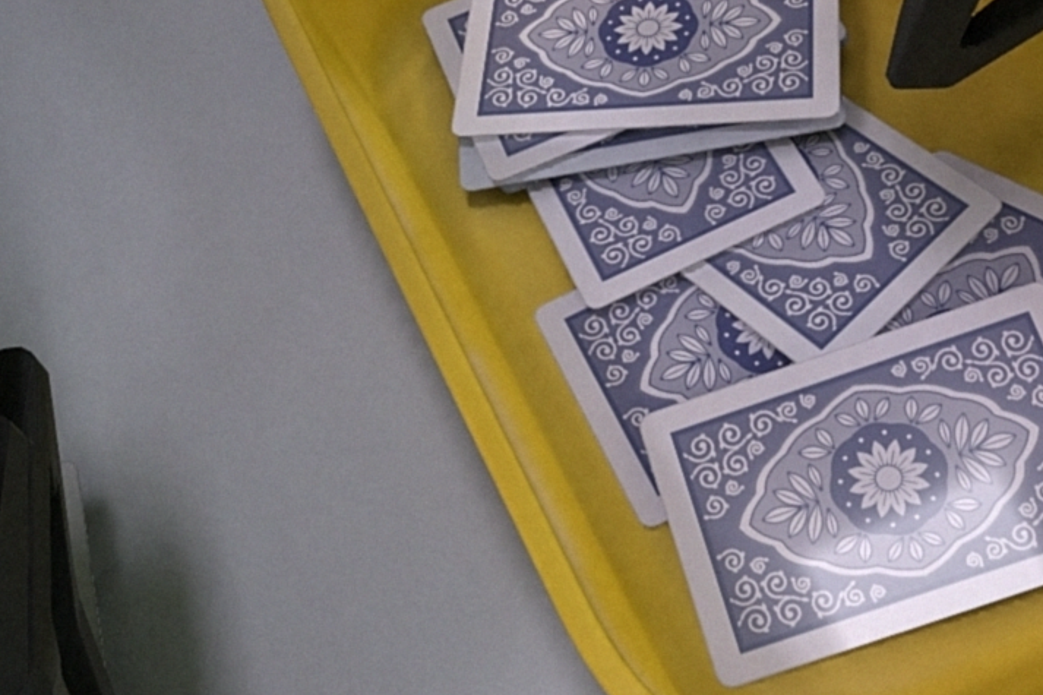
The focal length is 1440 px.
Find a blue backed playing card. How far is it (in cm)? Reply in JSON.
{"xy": [657, 54], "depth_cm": 32.7}
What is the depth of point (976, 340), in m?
0.287
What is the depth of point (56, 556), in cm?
23.5
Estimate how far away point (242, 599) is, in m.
0.295
